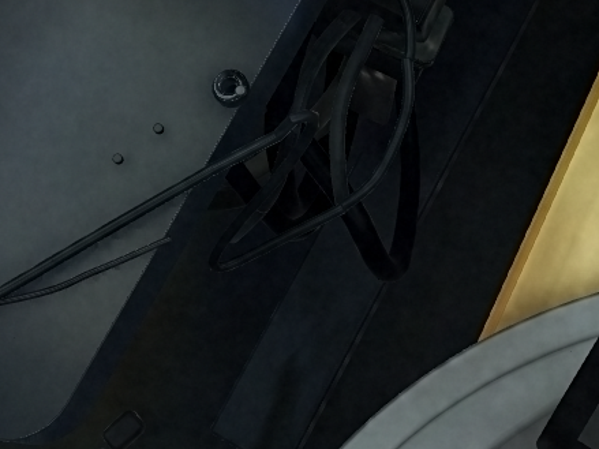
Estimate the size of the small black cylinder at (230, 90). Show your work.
Real size ≈ 1.0 cm
Edge pixels: (230, 69), (230, 107)
Size in pixels = 107 − 69 = 38 px
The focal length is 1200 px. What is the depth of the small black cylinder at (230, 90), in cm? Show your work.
Depth = focal length × real size / size in pixels = 1200 × 1.0 / 38 = 31.6 cm
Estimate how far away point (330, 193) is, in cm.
38.7
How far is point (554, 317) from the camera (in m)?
0.312
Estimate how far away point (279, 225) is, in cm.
43.6
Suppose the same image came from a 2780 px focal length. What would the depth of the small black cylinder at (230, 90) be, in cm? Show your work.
Depth = focal length × real size / size in pixels = 2780 × 1.0 / 38 = 73.2 cm
